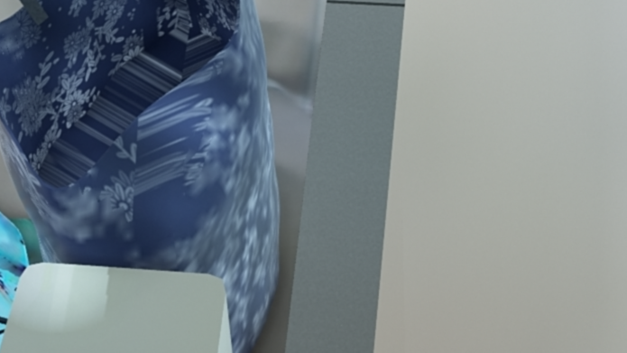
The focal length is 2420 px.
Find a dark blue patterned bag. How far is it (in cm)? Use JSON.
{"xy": [100, 96], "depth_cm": 167.5}
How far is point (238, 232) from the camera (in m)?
1.58
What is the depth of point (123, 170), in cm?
149.2
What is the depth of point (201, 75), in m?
1.51
